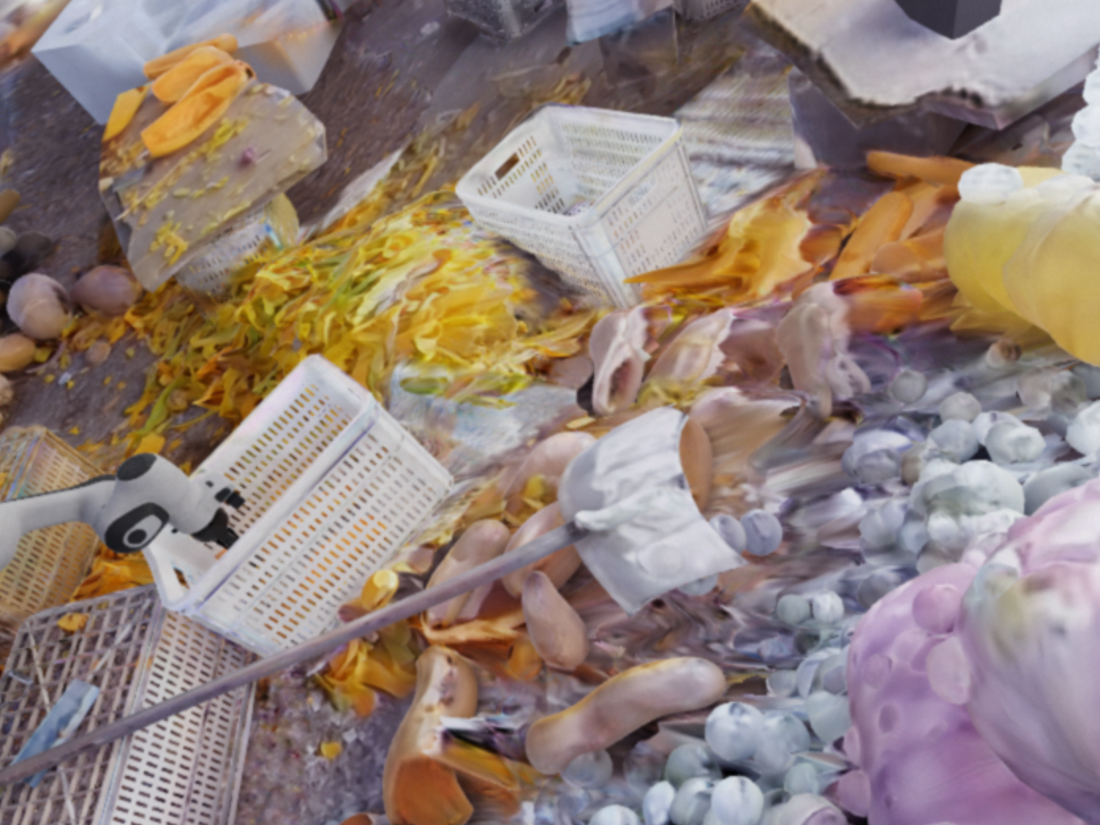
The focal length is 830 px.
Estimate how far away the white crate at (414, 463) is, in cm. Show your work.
Real span ~ 50.6 cm
Edges: (197, 622), (386, 410)
Apparent span = sqrt((386 - 197)**2 + (622 - 410)**2) = 284 px
Distance from the camera = focal length * real span / apparent span = 830 * 50.6 / 284 = 147.9 cm
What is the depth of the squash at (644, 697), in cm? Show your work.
Real span ~ 33.8 cm
Edges: (526, 751), (717, 665)
Apparent span = sqrt((717 - 526)**2 + (751 - 665)**2) = 209 px
Distance from the camera = focal length * real span / apparent span = 830 * 33.8 / 209 = 134.2 cm
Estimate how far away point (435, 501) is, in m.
1.698
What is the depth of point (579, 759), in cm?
132.9
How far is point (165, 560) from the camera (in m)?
1.644
